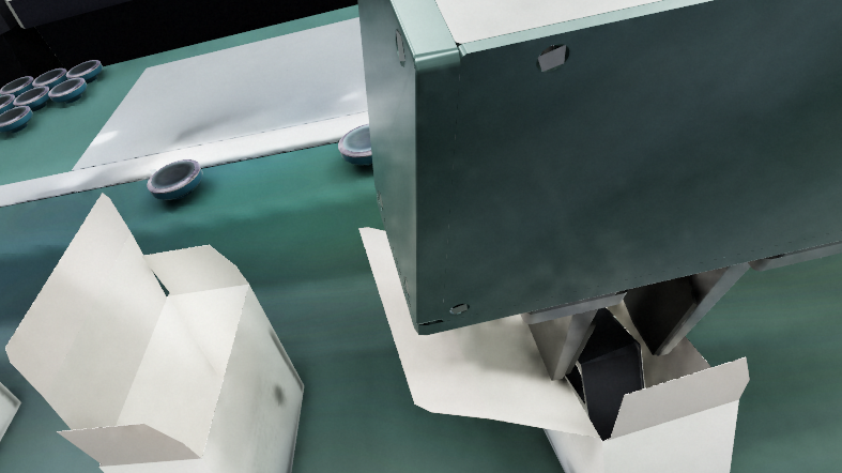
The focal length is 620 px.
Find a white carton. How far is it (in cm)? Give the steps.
Pixel: (162, 368)
Opposite edges: (99, 464), (259, 304)
Size in pixels = √((259 - 99)² + (464 - 304)²) = 226 px
True size ≈ 11.0 cm
Distance = focal length × true size / size in pixels = 620 × 11.0 / 226 = 30.2 cm
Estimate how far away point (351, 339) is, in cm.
39.9
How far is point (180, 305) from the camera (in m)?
0.340
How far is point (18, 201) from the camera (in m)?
0.681
